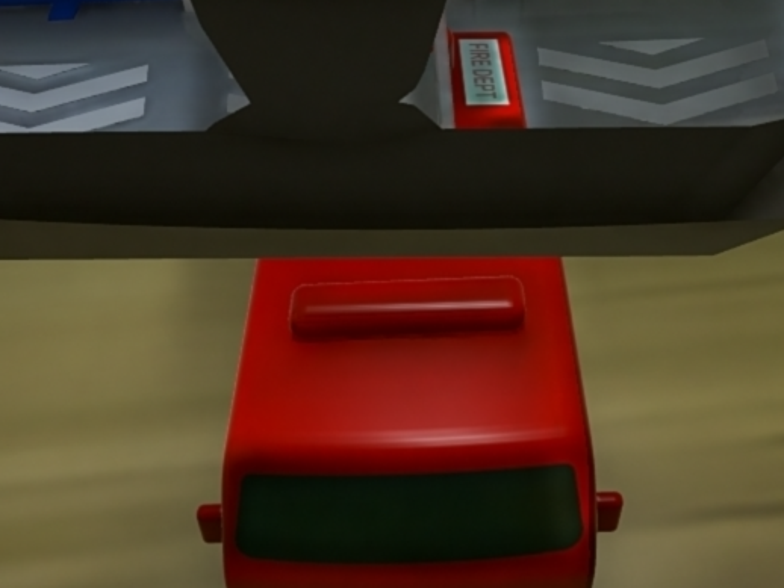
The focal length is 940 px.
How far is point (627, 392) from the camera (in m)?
0.156
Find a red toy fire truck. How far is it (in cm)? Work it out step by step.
Location: (450, 380)
Endpoints: (221, 485), (596, 485)
Apparent size = 596 − 221 = 375 px
Actual size ≈ 3.8 cm
Distance = focal length × actual size ÷ apparent size = 940 × 3.8 ÷ 375 = 9.5 cm
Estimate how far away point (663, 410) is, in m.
0.153
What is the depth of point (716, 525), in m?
0.137
